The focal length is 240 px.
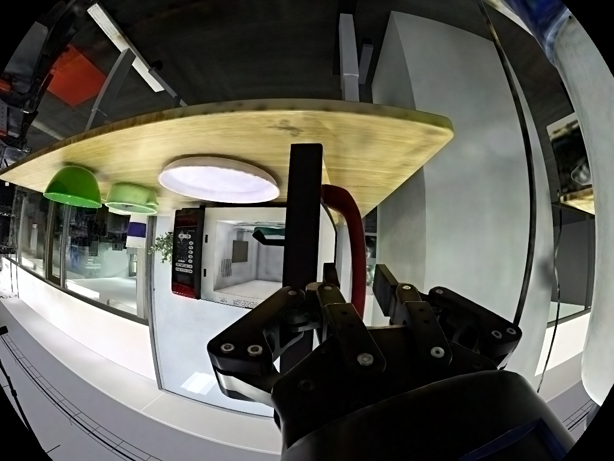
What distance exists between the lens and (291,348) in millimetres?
181

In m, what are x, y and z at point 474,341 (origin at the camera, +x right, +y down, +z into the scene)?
(0.089, 0.059, 0.094)

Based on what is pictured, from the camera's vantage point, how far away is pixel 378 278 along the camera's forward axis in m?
0.153

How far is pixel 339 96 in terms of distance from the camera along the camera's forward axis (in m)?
1.274

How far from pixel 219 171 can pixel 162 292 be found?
0.967m

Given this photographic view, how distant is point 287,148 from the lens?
12.21 inches

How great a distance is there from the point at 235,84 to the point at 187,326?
136.6 centimetres

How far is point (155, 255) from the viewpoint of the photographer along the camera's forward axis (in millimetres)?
1049

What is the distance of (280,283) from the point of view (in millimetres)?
883

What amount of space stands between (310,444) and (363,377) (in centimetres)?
3.1

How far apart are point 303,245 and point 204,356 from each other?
1147mm

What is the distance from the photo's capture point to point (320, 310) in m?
0.116

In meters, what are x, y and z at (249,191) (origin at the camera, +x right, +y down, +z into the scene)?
(-0.132, -0.090, 0.525)

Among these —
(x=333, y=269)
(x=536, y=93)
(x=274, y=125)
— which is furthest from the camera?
(x=536, y=93)

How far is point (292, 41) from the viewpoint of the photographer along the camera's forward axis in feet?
2.812

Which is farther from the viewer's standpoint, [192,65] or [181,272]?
[192,65]

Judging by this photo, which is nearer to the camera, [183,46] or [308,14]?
[308,14]

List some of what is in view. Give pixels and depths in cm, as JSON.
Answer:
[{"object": "light green bowl", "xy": [137, 192], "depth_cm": 46.8}, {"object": "white cup", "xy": [136, 227], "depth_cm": 76.6}, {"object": "light purple plate", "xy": [181, 179], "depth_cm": 44.3}, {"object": "bright green bowl", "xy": [81, 189], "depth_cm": 31.2}, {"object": "green plant", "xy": [168, 238], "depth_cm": 75.3}]
